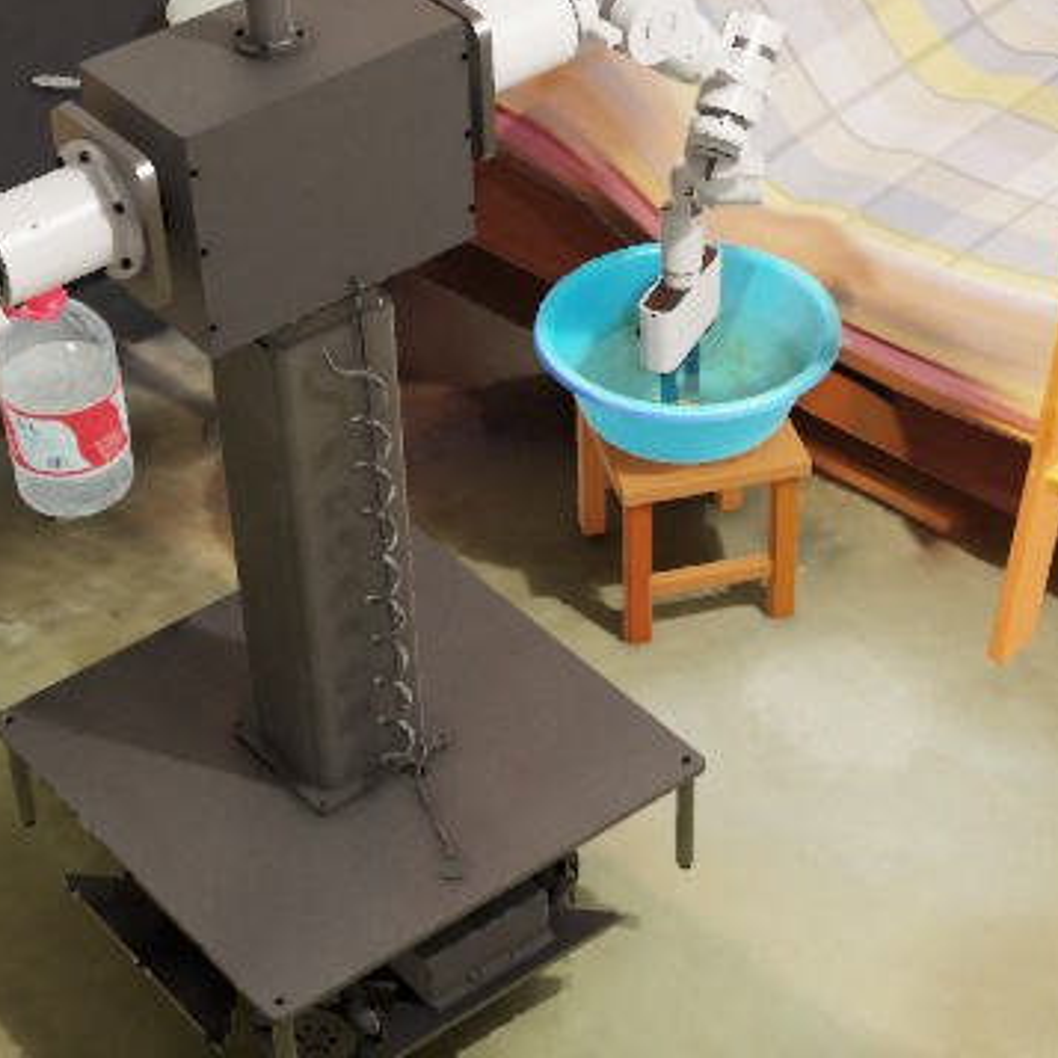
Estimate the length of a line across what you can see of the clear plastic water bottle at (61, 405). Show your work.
Physical span: about 16.5 cm
Edges: (3, 415), (123, 395)
Apparent span = sqrt((123 - 3)^2 + (415 - 395)^2) = 122 px
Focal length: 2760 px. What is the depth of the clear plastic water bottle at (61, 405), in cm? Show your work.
Distance = focal length * physical span / apparent span = 2760 * 16.5 / 122 = 373.3 cm
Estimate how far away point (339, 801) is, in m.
2.922
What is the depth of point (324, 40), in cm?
246.8
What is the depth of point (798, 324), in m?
3.456
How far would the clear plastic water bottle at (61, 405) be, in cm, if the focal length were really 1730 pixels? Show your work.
Distance = focal length * physical span / apparent span = 1730 * 16.5 / 122 = 234.0 cm
